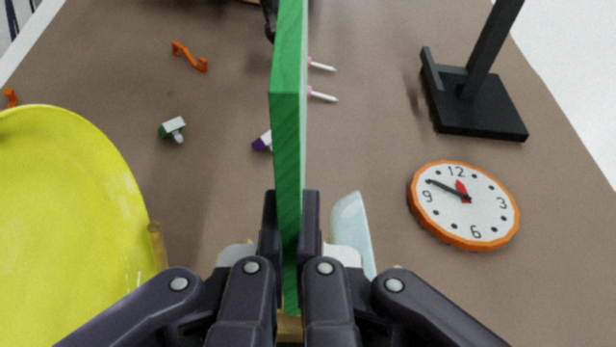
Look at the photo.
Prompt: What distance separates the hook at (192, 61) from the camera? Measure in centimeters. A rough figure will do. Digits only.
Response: 63

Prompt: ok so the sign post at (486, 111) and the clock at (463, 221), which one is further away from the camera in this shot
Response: sign post

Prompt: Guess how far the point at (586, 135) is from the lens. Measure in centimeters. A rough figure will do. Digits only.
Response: 67

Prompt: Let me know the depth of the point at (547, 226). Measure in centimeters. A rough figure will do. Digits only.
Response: 53

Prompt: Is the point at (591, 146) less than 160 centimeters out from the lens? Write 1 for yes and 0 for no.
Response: 1

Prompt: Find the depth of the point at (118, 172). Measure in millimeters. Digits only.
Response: 289

